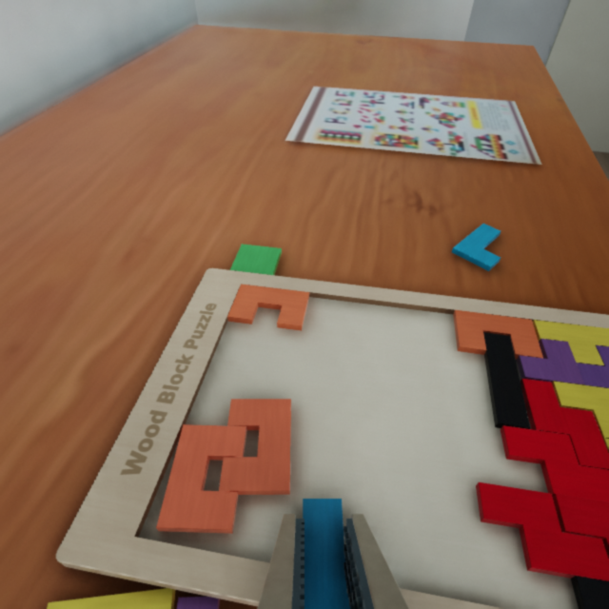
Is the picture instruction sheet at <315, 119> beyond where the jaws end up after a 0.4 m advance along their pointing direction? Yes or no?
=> no
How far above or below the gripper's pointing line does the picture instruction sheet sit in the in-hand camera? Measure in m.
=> up: 0.306 m
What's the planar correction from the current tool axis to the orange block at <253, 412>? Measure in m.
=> left: 0.031 m; up: 0.034 m
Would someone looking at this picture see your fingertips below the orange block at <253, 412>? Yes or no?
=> yes
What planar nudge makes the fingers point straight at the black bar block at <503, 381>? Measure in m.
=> right: 0.097 m; up: 0.047 m
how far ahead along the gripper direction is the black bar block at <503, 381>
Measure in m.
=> 0.072 m
